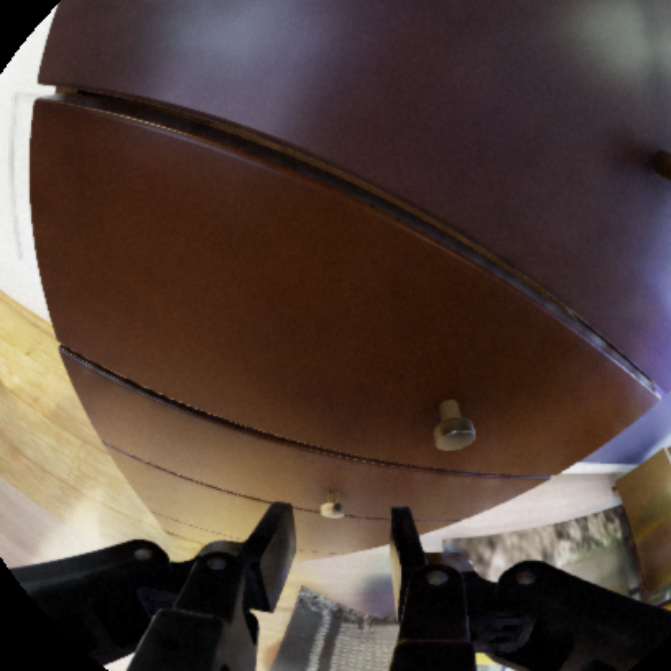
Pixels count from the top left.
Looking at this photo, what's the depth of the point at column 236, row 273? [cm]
7.7 centimeters.
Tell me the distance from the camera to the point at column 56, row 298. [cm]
8.7 centimeters.
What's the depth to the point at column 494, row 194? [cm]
5.7 centimeters.
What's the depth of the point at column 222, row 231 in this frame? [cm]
6.8 centimeters.
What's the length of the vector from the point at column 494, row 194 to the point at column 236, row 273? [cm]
6.7 centimeters.
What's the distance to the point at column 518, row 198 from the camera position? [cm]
5.7 centimeters.
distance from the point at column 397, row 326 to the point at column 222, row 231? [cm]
5.4 centimeters.
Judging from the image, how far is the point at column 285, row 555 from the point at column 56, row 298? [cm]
12.7 centimeters.
